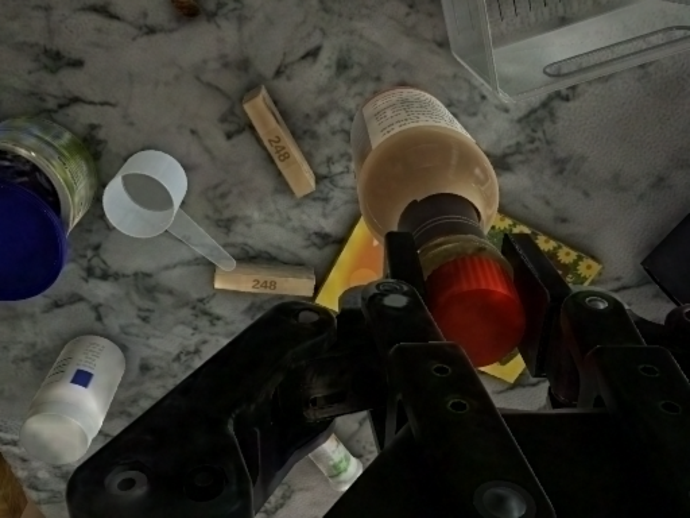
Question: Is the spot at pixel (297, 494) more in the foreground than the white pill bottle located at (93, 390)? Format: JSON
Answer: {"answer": false}

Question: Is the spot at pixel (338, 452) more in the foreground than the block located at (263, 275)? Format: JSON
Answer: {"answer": false}

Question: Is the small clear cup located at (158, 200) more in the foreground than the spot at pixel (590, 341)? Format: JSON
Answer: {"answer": false}

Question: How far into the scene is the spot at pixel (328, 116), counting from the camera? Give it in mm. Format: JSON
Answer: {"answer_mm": 449}

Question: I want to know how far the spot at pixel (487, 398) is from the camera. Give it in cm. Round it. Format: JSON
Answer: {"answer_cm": 9}

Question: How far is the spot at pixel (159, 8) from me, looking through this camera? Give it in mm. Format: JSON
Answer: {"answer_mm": 412}

